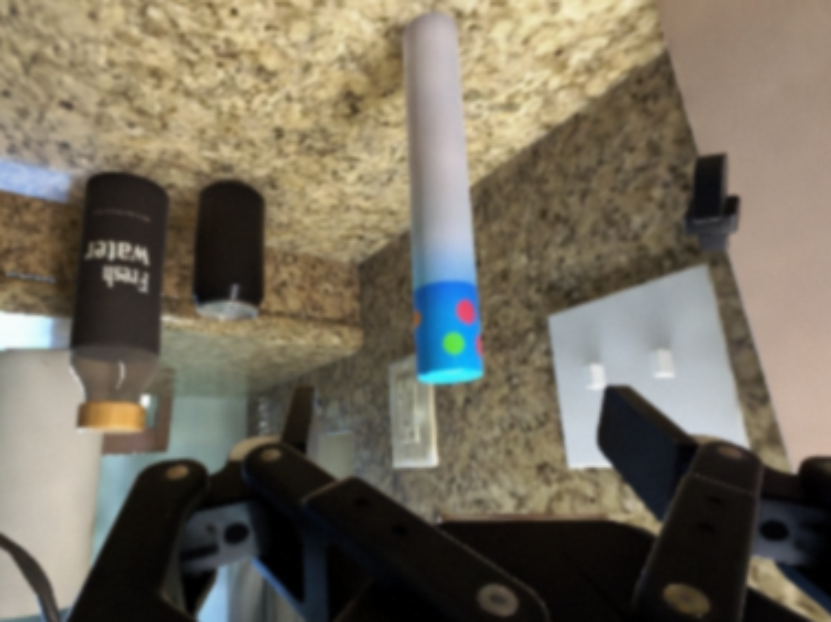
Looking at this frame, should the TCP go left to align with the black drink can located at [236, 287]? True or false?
true

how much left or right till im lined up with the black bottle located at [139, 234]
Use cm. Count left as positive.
22

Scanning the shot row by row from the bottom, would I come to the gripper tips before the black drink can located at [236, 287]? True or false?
true

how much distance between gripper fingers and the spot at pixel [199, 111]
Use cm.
32

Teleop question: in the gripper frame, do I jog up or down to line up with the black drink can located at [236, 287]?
down

